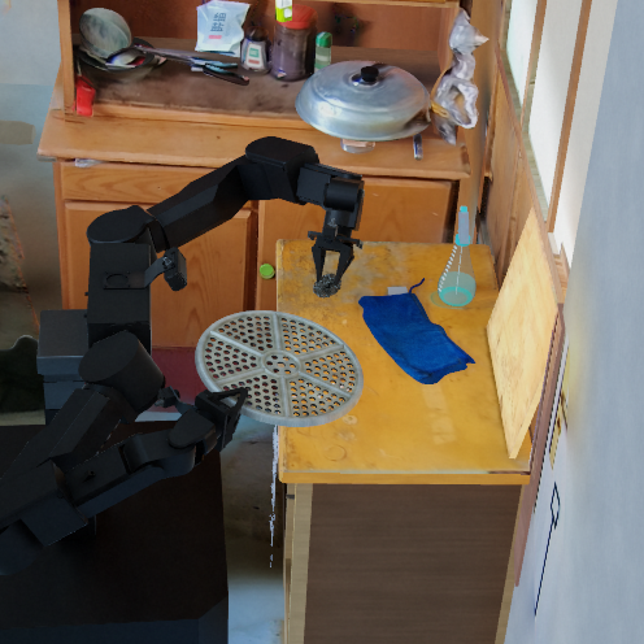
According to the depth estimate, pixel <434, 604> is 2.9 m from the camera.
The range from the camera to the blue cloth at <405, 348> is 3.0 m.
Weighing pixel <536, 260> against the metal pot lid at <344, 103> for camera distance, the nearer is pixel <536, 260>.
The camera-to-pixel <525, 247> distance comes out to 2.9 m.
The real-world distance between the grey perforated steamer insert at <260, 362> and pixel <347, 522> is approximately 0.3 m.
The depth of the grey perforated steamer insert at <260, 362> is 2.7 m.
